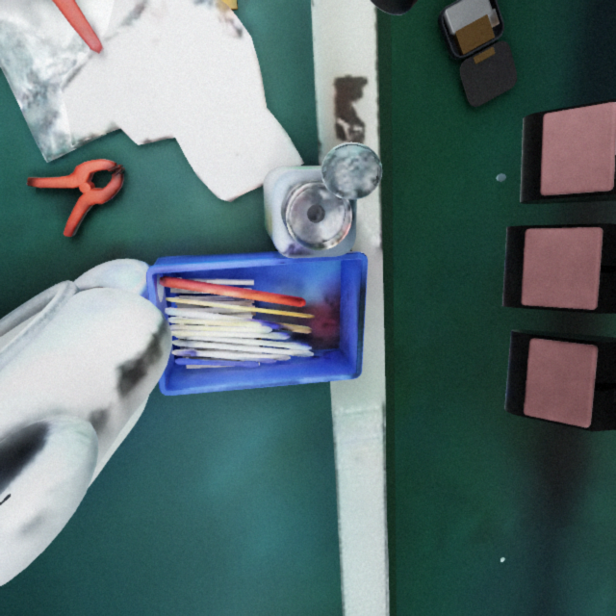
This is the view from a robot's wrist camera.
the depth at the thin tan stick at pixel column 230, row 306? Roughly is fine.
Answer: 34 centimeters
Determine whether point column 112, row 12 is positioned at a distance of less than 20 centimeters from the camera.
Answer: nope
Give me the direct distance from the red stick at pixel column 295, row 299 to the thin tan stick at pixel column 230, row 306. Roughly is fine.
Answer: 5 centimeters
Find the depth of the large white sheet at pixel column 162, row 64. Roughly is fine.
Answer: 32 centimeters
